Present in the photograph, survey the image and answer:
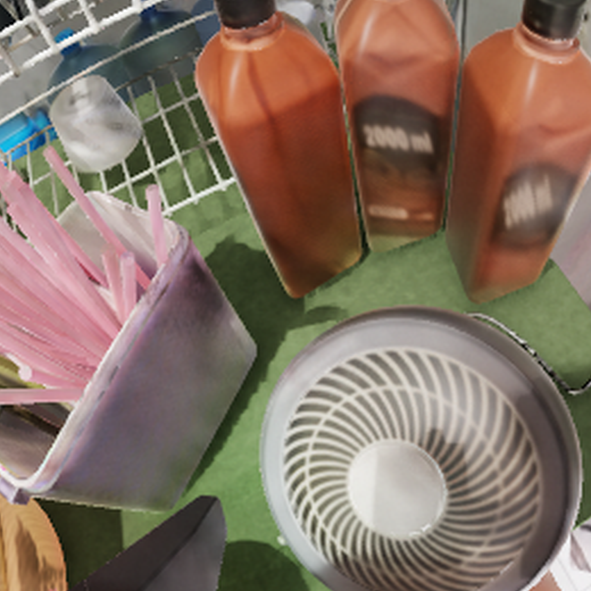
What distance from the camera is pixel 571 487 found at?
9.12 inches

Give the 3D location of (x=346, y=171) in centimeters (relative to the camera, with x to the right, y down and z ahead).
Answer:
(3.3, -8.3, 34.9)

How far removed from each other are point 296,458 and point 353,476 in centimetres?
4.4

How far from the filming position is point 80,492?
0.27 m

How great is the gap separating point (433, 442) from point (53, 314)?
0.770ft

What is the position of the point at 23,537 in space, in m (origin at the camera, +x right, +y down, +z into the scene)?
(-0.204, 0.166, 0.323)

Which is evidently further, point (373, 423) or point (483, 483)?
point (373, 423)

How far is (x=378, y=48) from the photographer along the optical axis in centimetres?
26.8

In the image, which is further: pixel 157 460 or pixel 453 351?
pixel 157 460

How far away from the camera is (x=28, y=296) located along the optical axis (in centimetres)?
29.1

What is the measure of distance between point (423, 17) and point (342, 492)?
0.27m

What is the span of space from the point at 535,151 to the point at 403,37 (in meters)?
0.10

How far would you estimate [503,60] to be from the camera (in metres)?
0.24

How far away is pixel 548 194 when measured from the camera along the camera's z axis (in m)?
0.29

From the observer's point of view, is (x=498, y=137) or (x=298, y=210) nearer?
(x=498, y=137)

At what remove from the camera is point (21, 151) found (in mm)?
1349

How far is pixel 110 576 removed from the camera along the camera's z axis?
73 mm
